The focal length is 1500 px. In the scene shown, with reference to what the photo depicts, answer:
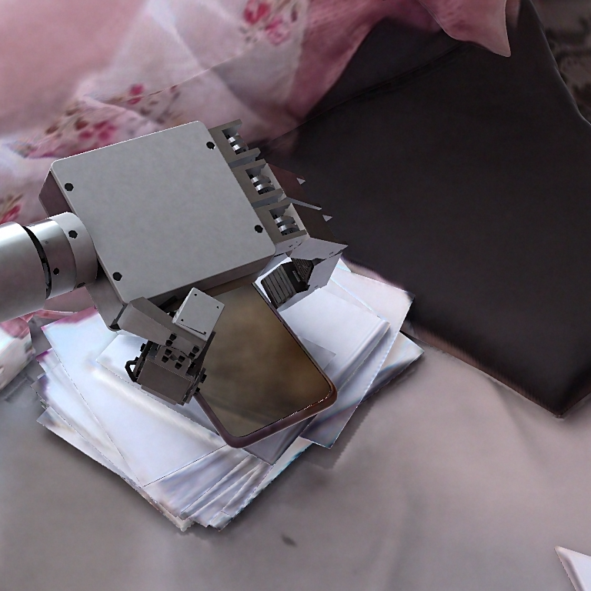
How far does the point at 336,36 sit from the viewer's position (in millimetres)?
1144

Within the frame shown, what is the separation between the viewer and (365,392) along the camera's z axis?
3.278ft

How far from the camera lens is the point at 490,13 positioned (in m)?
1.151

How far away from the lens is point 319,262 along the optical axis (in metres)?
0.930

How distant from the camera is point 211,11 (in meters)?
1.023

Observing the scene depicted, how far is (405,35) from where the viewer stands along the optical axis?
1.208 m

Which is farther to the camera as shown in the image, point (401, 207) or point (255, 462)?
point (401, 207)

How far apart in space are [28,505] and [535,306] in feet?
1.227

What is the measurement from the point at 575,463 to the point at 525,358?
8.2cm

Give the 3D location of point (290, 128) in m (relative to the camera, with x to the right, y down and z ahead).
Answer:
(-0.004, -0.131, 1.181)

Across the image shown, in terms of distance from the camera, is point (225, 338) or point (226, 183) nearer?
point (226, 183)

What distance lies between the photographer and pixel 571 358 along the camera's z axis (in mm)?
1026

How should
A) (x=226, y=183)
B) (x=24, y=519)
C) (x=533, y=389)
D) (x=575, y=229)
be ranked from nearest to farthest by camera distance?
1. (x=226, y=183)
2. (x=24, y=519)
3. (x=533, y=389)
4. (x=575, y=229)

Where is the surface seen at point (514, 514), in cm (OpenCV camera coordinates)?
(14.1, 14.1, 96.3)

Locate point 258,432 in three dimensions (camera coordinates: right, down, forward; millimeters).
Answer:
(-22, 84, 912)

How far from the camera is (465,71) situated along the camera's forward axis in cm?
123.1

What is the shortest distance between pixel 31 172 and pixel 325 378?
0.245m

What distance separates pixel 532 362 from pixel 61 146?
0.355m

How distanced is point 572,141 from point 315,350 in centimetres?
30.9

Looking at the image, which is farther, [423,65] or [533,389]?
[423,65]

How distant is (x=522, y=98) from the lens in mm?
1207

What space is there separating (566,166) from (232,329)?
1.117ft

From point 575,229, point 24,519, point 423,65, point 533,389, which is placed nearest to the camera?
point 24,519
